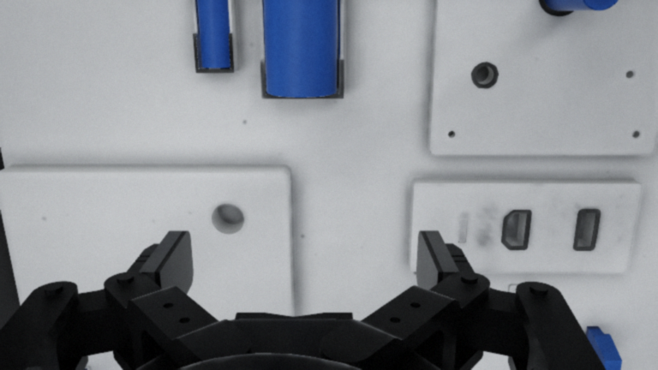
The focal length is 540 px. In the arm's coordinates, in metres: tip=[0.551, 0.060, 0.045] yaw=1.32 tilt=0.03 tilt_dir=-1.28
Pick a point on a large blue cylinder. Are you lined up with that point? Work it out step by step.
Large blue cylinder: pixel (286, 32)
Going straight down, the gripper lands at: (315, 183)
Offset right in the image ≈ -0.010 m
Offset up in the image ≈ 0.078 m
Image right, in the arm's axes = (cos(yaw), sin(yaw)) = (cos(1.32), sin(1.32)) = (0.248, 0.969)
Image up, in the arm's axes = (-sin(yaw), cos(yaw)) = (-0.969, 0.248)
Move = offset right × image right + offset up × image up = -0.010 × (0.248, 0.969) + 0.078 × (-0.969, 0.248) = (-0.078, 0.010) m
Goal = tip + move = (0.551, 0.060) + (-0.078, 0.010) = (0.473, 0.070) m
Distance to move = √((-0.078)² + 0.010²) = 0.079 m
Lined up (within 0.02 m)? 0.079 ≥ 0.02, so no
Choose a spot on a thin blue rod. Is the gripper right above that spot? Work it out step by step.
Thin blue rod: pixel (218, 37)
Going straight down, the gripper lands at: (315, 183)
Offset right in the image ≈ -0.044 m
Offset up in the image ≈ 0.075 m
Image right, in the arm's axes = (cos(yaw), sin(yaw)) = (cos(1.32), sin(1.32)) = (0.248, 0.969)
Image up, in the arm's axes = (-sin(yaw), cos(yaw)) = (-0.969, 0.248)
Move = offset right × image right + offset up × image up = -0.044 × (0.248, 0.969) + 0.075 × (-0.969, 0.248) = (-0.084, -0.024) m
Goal = tip + move = (0.551, 0.060) + (-0.084, -0.024) = (0.467, 0.036) m
Distance to move = √((-0.084)² + (-0.024)²) = 0.087 m
Lined up (within 0.02 m)? 0.087 ≥ 0.02, so no
